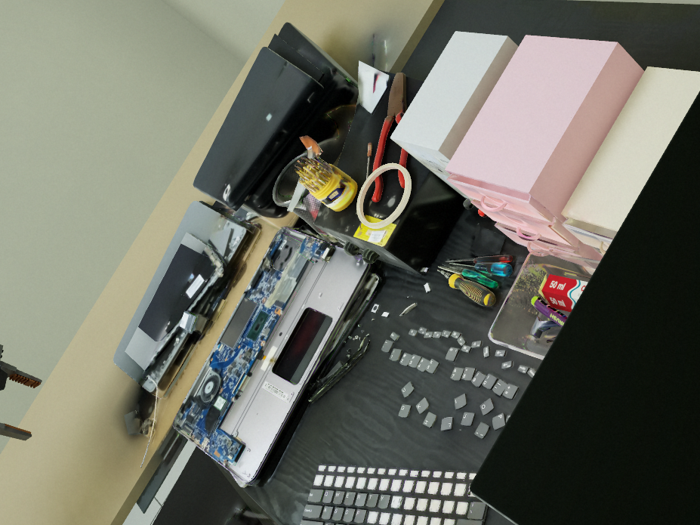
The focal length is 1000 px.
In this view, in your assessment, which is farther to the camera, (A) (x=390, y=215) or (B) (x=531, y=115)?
(A) (x=390, y=215)

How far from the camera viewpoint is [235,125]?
5.052 feet

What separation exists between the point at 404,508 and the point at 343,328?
28.9 cm

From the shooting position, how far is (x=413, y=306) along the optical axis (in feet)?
4.042

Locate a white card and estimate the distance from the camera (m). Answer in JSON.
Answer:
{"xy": [374, 81], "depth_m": 1.412}

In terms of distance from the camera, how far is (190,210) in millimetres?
1709

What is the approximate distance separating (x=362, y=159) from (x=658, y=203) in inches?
33.07

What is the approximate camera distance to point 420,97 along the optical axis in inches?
45.96

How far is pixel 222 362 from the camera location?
1.433m

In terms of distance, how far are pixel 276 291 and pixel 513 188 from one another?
52.0 cm

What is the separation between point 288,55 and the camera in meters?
1.582

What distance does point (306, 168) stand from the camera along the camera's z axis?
129.0 centimetres

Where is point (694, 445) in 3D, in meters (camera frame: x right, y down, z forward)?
(0.151, 0.080, 0.439)

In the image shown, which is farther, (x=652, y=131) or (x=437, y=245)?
(x=437, y=245)

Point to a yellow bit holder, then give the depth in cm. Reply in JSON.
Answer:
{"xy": [333, 191], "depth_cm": 128.9}

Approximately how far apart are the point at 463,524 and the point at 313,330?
405mm

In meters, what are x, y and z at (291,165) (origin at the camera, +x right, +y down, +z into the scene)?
(-0.083, -0.138, 1.421)

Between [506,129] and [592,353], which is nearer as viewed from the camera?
[592,353]

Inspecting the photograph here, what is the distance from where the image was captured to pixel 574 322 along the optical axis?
52.2 centimetres
